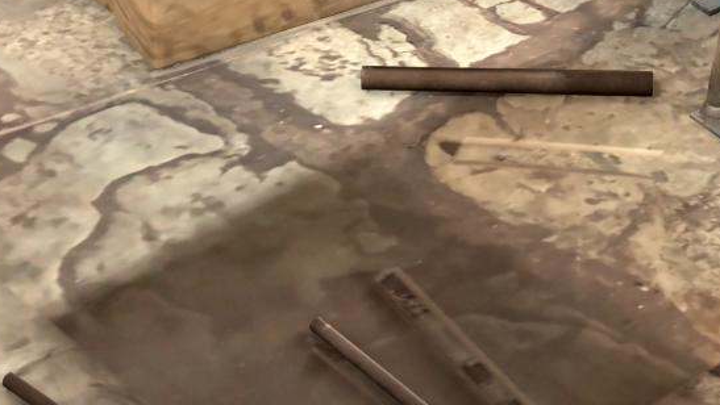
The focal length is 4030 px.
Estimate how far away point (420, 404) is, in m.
3.062
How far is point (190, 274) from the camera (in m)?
3.226
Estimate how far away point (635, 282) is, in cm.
320.6
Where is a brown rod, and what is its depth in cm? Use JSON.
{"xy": [345, 345], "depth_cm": 312.6}
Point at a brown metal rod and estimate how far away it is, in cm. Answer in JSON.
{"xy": [387, 78], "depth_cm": 342.8}
